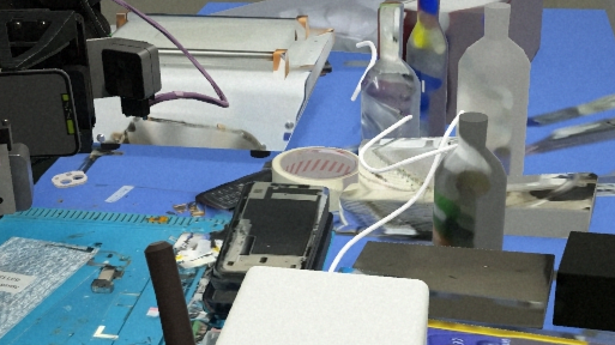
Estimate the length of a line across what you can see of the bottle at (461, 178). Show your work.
True size ≈ 6.0 cm
Endpoints: (433, 177), (506, 182)
Size in the image = √((506 - 433)² + (182 - 177)²) = 73 px
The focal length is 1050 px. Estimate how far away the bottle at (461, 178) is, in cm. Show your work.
Depth = focal length · true size / size in the image = 1050 · 6.0 / 73 = 86.3 cm
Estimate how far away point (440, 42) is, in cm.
109.5
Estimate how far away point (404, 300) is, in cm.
62.9
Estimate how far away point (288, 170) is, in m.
1.04
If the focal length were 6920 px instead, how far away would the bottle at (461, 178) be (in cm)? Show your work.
Depth = focal length · true size / size in the image = 6920 · 6.0 / 73 = 568.8 cm
